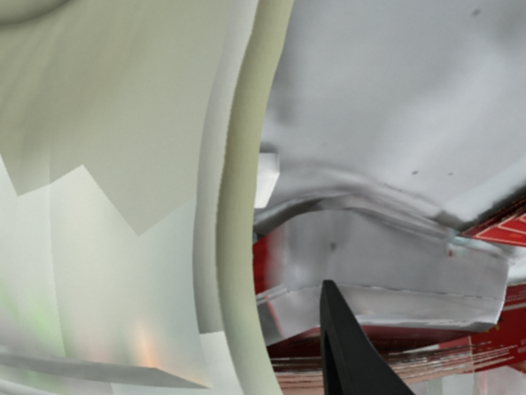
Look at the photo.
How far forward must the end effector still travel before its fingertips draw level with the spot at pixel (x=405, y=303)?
32 mm along the approach axis.
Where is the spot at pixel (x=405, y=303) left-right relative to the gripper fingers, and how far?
Looks like 67 mm right.
